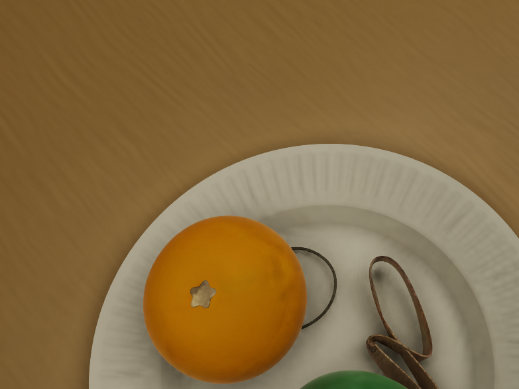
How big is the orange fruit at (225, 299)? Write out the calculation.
Actual size ≈ 7.3 cm
Opposite edges: (178, 370), (272, 230)
Size in pixels = sqrt((272 - 178)^2 + (370 - 230)^2) = 169 px
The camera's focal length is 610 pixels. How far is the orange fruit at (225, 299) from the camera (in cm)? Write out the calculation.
Distance from the camera = focal length * actual size / size in pixels = 610 * 7.3 / 169 = 26.3 cm
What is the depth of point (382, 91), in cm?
36.3
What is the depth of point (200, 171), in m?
0.346
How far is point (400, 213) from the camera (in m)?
0.319
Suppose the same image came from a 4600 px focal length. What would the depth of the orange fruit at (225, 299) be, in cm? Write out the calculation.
Distance from the camera = focal length * actual size / size in pixels = 4600 * 7.3 / 169 = 198.7 cm
